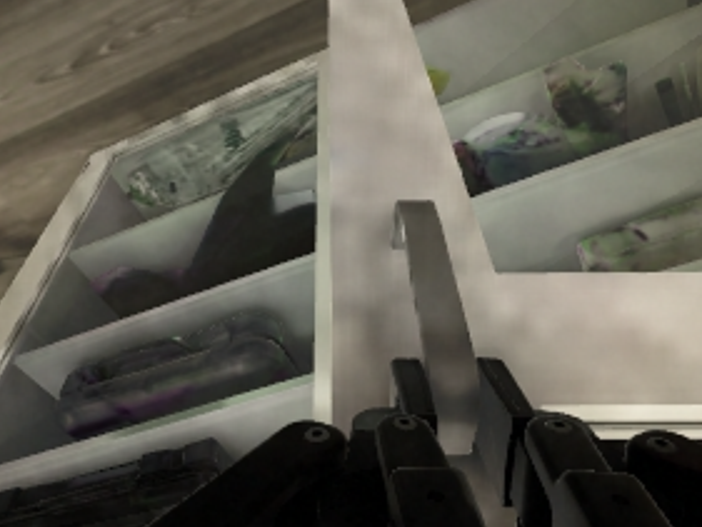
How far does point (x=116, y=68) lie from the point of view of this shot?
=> 1.30 m.
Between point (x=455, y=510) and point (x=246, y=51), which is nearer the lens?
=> Point (x=455, y=510).
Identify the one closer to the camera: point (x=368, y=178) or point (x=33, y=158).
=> Point (x=368, y=178).
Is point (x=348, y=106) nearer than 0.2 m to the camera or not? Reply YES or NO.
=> NO.
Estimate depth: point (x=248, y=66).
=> 1.31 m.
